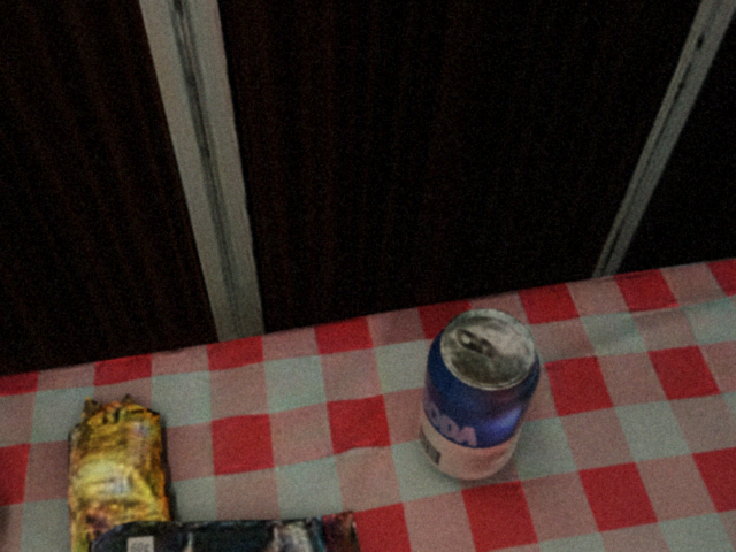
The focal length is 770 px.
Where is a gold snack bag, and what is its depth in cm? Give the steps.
Position in the image: (128, 478)
Endpoints: (67, 475), (164, 467)
Size in the image = √((164 - 67)² + (475 - 467)²) = 97 px
True size ≈ 5.9 cm
Distance from the camera = focal length × true size / size in the image = 770 × 5.9 / 97 = 46.8 cm
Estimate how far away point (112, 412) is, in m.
0.51
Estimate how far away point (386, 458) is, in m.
0.51
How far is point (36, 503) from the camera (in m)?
0.49
